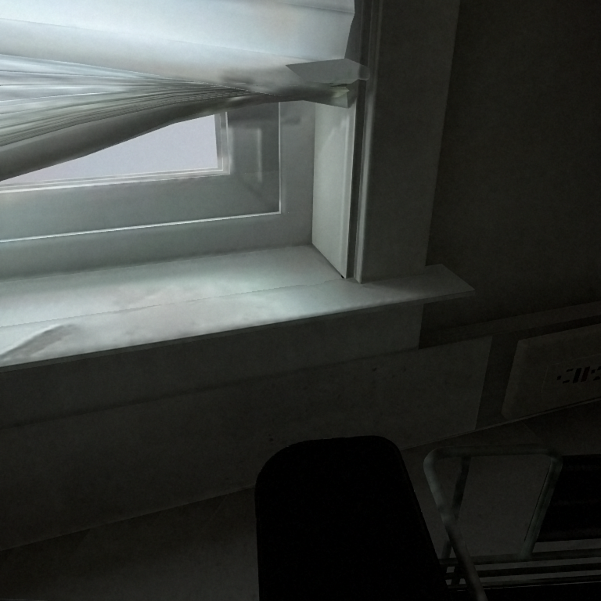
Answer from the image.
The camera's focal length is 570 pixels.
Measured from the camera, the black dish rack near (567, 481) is 28.5cm away.
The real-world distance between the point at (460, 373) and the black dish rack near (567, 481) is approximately 20.1cm.
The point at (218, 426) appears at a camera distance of 42.3cm.
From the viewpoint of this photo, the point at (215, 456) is 43.5cm away.
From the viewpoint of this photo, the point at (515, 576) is 39.5cm away.
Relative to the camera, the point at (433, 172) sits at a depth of 38.3cm.
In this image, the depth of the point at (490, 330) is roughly 48.3cm.
